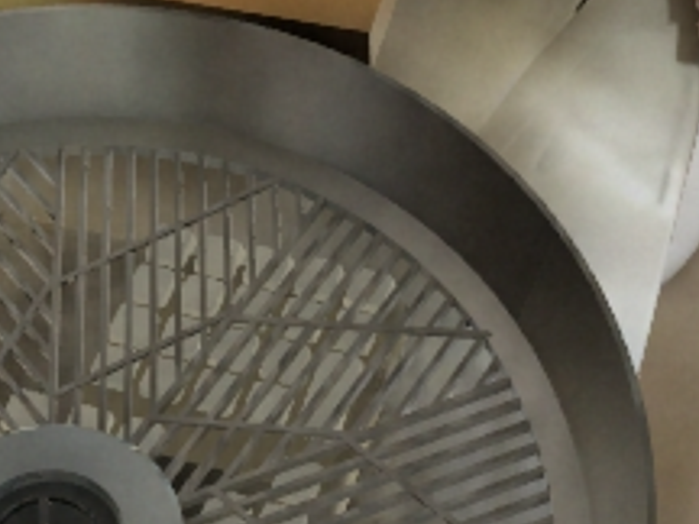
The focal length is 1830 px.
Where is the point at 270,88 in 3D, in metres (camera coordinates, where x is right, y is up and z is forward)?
(-0.028, 0.062, 0.657)

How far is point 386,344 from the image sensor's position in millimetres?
623

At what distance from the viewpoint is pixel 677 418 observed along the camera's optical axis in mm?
1442

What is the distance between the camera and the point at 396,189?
648 millimetres

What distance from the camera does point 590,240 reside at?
2.260 feet

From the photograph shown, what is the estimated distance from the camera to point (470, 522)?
580 millimetres

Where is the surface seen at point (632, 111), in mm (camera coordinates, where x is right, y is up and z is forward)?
(108, 58, 726)

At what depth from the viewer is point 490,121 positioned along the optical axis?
0.726 metres

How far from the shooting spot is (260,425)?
0.607 m

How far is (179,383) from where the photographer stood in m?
0.620

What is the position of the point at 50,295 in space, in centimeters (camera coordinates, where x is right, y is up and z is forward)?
(-10.9, -1.2, 66.0)

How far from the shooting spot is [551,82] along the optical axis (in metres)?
0.737
